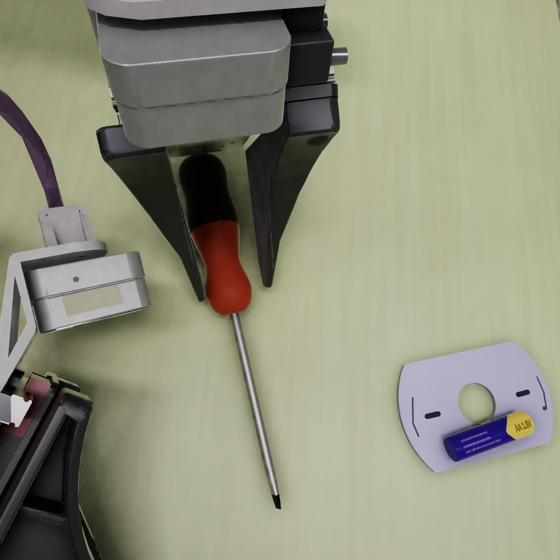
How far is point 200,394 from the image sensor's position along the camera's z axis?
0.827 ft

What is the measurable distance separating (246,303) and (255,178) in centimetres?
6.9

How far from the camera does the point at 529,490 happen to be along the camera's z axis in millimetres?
258

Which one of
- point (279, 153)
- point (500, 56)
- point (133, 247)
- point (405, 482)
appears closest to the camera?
point (279, 153)

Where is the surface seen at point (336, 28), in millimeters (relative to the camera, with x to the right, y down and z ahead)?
(44, -194, 346)

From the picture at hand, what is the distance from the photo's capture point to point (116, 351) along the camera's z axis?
0.832 ft

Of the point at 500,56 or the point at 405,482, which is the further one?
the point at 500,56

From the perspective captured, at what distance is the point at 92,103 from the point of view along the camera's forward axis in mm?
300

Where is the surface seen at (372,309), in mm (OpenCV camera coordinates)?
(58, 18, 280)

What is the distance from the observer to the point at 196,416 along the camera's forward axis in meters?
0.248

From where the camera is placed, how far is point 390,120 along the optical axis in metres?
0.325

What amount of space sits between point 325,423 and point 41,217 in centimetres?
18.1

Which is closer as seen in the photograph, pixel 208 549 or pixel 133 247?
pixel 208 549

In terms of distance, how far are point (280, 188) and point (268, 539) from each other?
18.0cm

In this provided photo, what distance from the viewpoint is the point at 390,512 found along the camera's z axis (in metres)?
0.245

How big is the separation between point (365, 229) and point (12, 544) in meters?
0.240

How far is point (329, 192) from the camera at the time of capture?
0.301 meters

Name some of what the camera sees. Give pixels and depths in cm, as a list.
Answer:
- red black flathead screwdriver (204, 217): 25.3 cm
